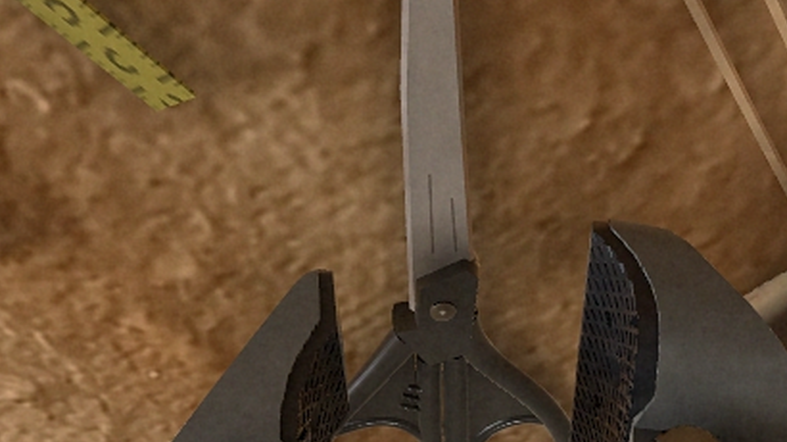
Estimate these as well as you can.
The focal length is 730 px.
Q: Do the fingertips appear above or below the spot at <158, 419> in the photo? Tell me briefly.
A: In the photo, the fingertips are above the spot at <158, 419>.
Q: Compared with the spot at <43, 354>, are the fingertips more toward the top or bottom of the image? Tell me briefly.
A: The fingertips are closer to the top edge than the spot at <43, 354>.
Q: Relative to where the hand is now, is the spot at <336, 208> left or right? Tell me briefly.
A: I'm going with left.
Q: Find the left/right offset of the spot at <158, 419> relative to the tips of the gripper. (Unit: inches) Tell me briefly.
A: Should be 2.8 inches left.
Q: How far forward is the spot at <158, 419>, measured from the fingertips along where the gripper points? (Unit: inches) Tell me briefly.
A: It's 0.3 inches.
